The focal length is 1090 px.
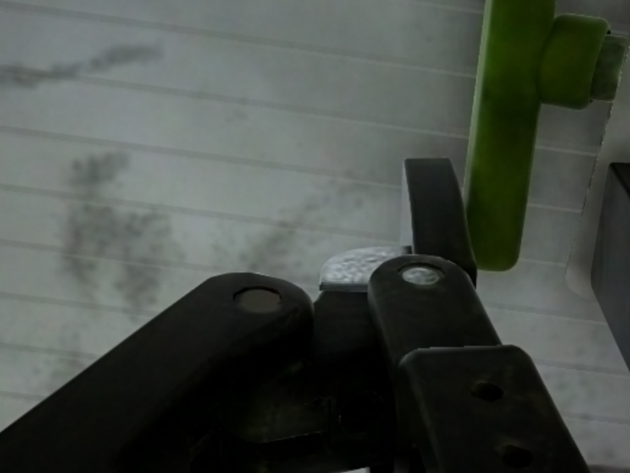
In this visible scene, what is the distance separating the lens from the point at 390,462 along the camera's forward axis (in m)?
0.13

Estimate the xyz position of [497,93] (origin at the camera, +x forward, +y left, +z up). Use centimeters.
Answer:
(15.3, -2.6, 2.0)

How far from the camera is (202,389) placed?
0.341 feet

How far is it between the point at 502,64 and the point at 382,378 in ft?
0.18

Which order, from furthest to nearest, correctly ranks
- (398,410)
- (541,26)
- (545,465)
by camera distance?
(541,26)
(398,410)
(545,465)

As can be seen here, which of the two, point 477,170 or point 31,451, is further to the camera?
point 477,170

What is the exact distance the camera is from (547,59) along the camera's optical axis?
0.15 m

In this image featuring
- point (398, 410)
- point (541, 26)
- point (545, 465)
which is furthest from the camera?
point (541, 26)

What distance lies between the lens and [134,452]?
0.312 feet

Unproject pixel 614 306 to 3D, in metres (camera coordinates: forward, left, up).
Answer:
(0.157, -0.043, -0.010)

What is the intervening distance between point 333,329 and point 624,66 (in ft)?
0.20

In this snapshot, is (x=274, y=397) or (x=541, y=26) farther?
(x=541, y=26)

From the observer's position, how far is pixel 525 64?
0.496 feet

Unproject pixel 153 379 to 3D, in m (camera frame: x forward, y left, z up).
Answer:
(0.103, 0.015, -0.014)

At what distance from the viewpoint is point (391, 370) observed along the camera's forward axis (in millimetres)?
109

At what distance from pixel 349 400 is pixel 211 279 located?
0.069ft

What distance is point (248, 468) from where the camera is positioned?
12.1cm

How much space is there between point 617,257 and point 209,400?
0.246ft

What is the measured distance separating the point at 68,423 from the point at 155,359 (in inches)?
0.48

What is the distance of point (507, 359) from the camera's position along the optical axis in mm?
99

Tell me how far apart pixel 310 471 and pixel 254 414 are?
1.0 centimetres

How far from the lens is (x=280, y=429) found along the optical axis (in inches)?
4.70

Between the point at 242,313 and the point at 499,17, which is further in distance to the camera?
the point at 499,17
